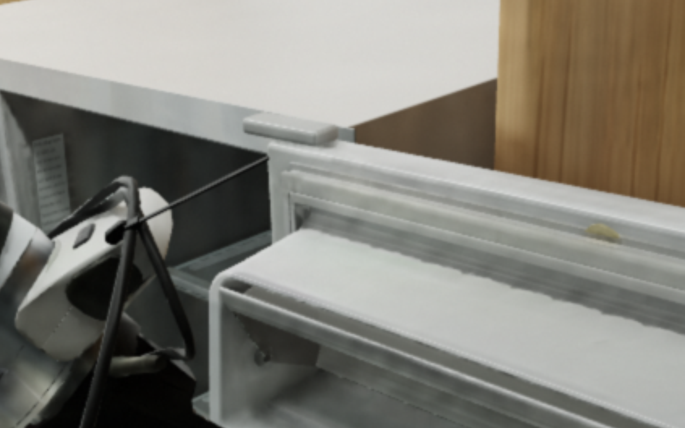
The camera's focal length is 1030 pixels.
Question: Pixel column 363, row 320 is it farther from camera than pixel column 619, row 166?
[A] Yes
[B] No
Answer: B

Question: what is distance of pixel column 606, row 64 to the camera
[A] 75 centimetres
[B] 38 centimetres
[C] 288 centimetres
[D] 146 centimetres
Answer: A

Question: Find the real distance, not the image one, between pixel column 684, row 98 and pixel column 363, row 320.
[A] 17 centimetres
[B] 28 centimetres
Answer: B

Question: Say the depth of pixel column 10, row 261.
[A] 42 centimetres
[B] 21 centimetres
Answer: A

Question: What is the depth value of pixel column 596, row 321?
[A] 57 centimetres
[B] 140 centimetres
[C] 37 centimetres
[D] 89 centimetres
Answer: A

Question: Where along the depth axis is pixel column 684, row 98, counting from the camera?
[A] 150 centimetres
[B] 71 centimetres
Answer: B

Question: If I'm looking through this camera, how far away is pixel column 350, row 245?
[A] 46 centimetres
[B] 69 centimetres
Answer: B

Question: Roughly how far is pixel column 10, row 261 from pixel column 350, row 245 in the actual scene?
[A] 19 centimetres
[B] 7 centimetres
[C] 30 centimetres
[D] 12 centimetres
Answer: C

